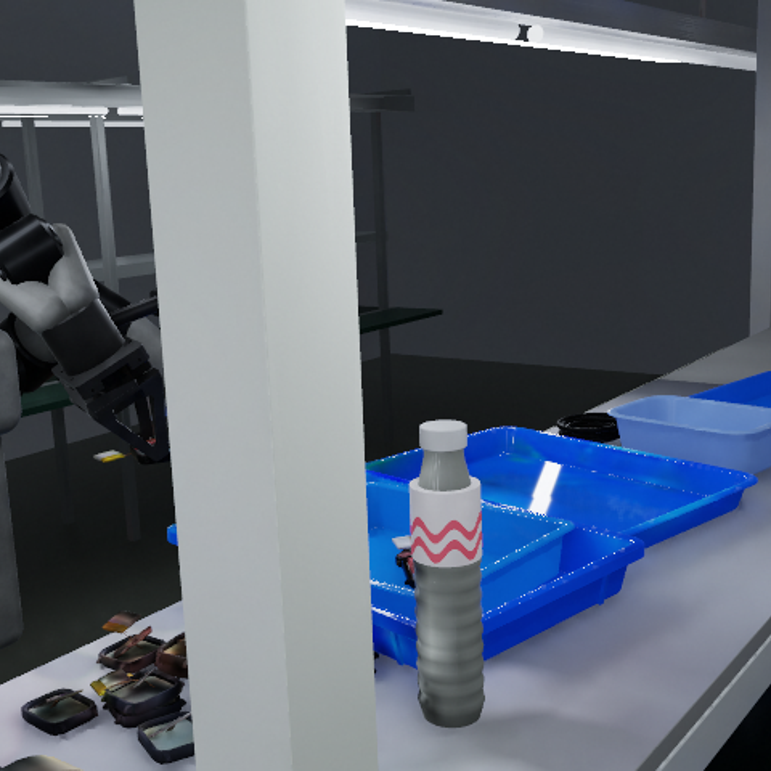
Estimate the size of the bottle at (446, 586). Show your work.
Physical size ~ 17.1 cm
Edges: (444, 451), (449, 727)
Apparent size = sqrt((449 - 444)**2 + (727 - 451)**2) = 276 px
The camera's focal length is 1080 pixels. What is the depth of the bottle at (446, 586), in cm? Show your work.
Depth = focal length * physical size / apparent size = 1080 * 17.1 / 276 = 66.9 cm
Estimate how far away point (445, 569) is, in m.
0.635
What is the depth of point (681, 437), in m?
1.135
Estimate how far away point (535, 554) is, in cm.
84.3
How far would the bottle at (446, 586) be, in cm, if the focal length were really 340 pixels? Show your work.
Depth = focal length * physical size / apparent size = 340 * 17.1 / 276 = 21.1 cm
